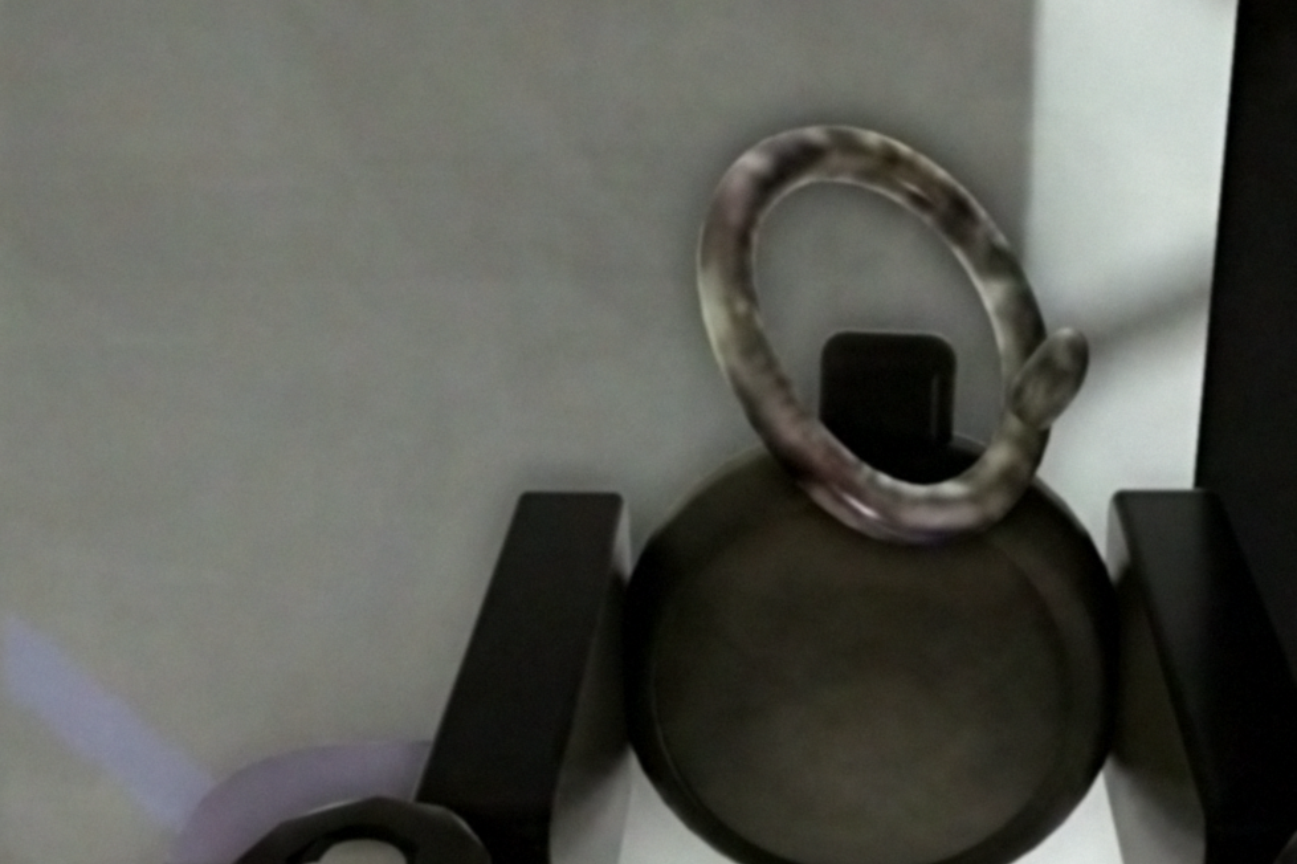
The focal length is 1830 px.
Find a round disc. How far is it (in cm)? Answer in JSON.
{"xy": [954, 652], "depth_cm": 11.5}
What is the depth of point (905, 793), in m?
0.12
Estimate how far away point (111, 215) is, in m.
0.14
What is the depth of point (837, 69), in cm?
13.4
